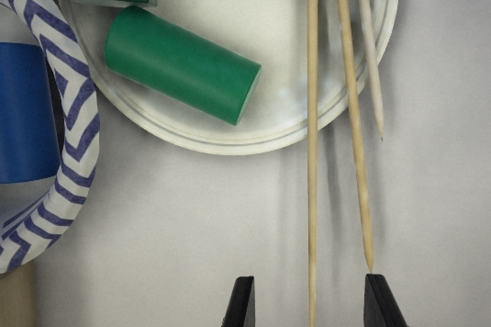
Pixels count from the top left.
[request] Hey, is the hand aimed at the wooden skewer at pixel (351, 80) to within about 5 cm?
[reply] No
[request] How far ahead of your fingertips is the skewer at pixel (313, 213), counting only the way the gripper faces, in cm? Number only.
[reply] 3.9
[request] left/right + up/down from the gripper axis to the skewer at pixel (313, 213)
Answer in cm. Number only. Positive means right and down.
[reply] 0.3, -1.7
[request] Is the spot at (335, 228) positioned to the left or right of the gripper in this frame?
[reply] right
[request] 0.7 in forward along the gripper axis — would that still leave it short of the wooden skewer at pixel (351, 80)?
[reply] Yes
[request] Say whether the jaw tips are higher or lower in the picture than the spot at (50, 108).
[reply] Lower
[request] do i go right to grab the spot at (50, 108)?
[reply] No
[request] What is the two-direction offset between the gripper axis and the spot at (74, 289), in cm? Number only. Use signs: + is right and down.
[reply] -12.5, 3.5
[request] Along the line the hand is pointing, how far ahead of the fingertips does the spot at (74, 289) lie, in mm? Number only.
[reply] 62
